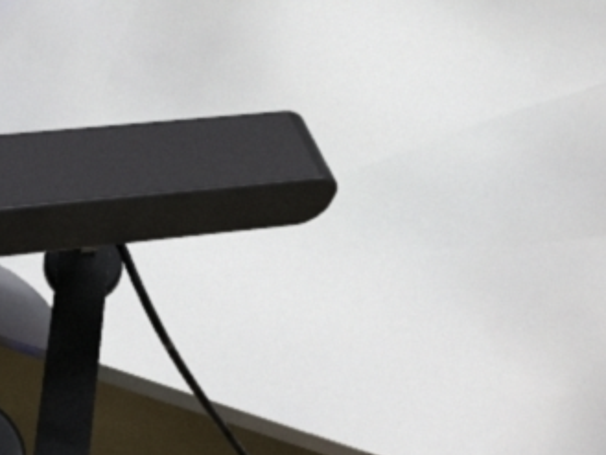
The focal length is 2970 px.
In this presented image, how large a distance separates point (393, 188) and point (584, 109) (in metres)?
0.12

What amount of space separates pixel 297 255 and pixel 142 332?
92mm

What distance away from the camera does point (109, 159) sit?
113.5 cm

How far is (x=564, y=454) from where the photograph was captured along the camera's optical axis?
151.6cm

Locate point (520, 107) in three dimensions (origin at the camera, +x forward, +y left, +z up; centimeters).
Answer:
(158.6, -11.6, 6.4)

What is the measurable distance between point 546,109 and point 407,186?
9.0cm

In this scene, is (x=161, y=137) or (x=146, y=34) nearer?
(x=161, y=137)

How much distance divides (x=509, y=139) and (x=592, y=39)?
77 millimetres

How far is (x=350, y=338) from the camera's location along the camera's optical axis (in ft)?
5.01

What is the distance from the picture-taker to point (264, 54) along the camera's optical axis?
1.58 metres

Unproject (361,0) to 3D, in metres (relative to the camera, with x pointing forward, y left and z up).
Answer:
(1.599, -0.032, 0.122)

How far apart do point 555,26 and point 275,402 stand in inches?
10.52

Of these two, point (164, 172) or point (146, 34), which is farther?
point (146, 34)

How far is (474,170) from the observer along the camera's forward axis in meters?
1.57

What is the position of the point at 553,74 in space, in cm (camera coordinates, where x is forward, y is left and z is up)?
(159.6, -13.5, 8.2)

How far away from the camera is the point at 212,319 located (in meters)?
1.52

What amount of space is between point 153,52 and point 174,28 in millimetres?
18

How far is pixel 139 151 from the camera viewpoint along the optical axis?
1144mm

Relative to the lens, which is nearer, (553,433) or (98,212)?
(98,212)

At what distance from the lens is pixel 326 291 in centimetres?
153.4

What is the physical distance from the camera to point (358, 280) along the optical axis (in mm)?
1538
